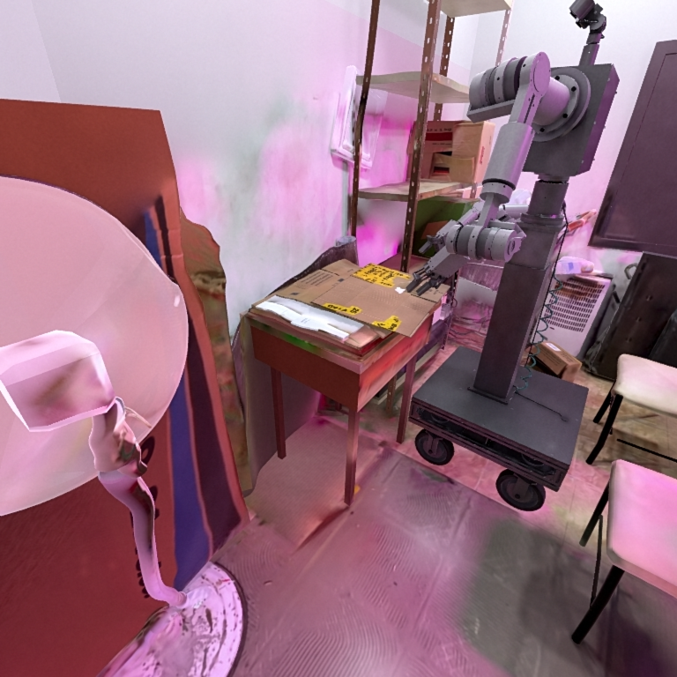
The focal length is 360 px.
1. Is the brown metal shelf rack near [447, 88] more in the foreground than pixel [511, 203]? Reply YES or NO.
YES
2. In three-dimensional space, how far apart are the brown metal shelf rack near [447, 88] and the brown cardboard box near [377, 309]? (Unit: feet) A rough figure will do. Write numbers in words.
Three feet
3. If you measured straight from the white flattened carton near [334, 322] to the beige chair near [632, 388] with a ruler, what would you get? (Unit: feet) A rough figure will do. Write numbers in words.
Five feet
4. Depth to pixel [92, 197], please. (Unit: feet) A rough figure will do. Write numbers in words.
Two feet
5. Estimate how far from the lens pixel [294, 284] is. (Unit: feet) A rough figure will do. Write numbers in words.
Five feet
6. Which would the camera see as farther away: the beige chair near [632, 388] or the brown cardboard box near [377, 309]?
The beige chair
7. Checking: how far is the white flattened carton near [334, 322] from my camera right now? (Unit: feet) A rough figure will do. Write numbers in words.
Four feet
